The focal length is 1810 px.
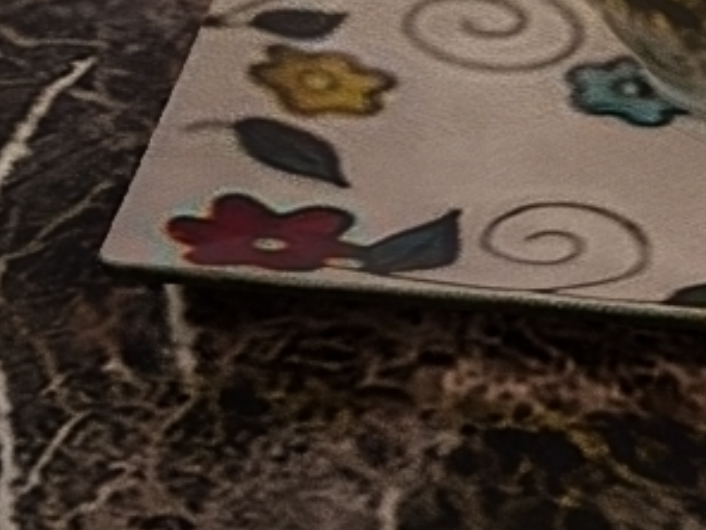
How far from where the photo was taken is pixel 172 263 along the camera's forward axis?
37.0 cm

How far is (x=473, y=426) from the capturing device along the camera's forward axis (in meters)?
0.360

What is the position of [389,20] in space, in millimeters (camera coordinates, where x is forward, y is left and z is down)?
(493, -10, -66)

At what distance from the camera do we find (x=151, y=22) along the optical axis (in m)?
0.511

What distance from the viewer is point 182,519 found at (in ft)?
1.099

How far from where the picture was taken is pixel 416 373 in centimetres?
37.5

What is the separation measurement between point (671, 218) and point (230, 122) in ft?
0.347

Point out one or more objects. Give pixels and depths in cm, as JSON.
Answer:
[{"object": "floral rectangular plate", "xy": [358, 127], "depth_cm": 44.1}]

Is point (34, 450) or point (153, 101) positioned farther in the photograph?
point (153, 101)

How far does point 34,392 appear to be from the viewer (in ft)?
1.203

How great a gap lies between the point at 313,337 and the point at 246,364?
0.055 ft

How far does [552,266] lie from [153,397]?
8.8 centimetres

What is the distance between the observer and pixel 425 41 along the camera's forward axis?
0.484 metres

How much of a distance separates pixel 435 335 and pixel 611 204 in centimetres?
5.8

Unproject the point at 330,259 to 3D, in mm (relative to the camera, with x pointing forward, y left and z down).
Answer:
(381, 5, -1)

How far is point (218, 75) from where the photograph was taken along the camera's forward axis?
447mm
